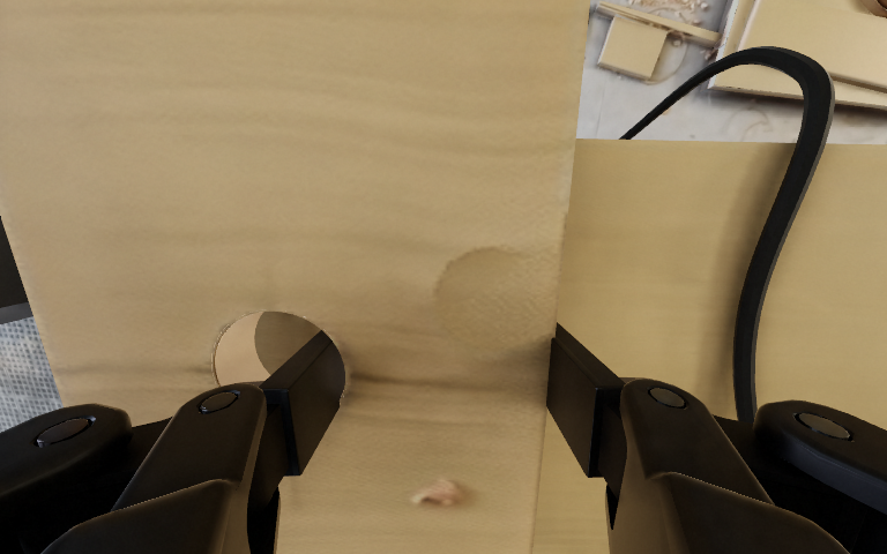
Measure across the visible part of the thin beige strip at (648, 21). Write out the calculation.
Real size ≈ 36.6 cm
Opposite edges: (596, 7), (718, 41)
Size in pixels = √((718 − 596)² + (41 − 7)²) = 127 px
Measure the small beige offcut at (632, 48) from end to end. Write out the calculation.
Real size ≈ 16.3 cm
Opposite edges: (605, 39), (658, 57)
Size in pixels = √((658 − 605)² + (57 − 39)²) = 56 px
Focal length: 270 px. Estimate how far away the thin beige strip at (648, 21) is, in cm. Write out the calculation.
Distance = focal length × real size / size in pixels = 270 × 36.6 / 127 = 77.8 cm
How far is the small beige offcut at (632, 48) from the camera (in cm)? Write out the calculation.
Distance = focal length × real size / size in pixels = 270 × 16.3 / 56 = 78.6 cm
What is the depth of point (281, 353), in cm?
14.0
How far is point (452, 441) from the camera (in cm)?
8.4
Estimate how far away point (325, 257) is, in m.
0.071
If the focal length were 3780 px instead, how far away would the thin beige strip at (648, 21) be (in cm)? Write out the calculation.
Distance = focal length × real size / size in pixels = 3780 × 36.6 / 127 = 1089.4 cm
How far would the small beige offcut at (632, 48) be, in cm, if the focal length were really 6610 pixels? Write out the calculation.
Distance = focal length × real size / size in pixels = 6610 × 16.3 / 56 = 1924.0 cm
